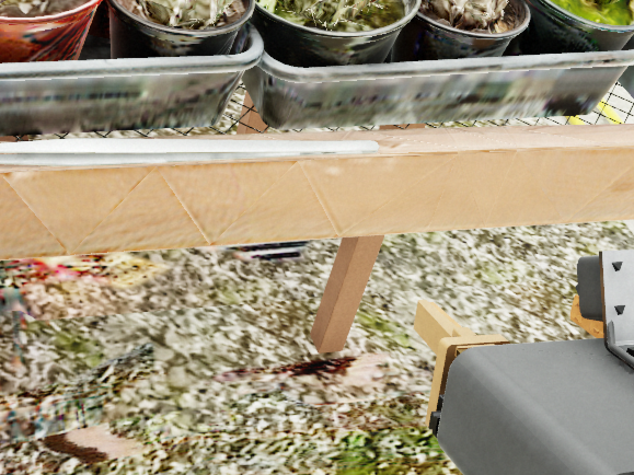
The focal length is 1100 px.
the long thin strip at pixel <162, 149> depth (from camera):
0.556m.
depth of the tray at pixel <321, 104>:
0.601m.
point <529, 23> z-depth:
0.649m.
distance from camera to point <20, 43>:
0.517m.
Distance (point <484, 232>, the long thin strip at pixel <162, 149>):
1.248m.
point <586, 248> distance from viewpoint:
1.785m.
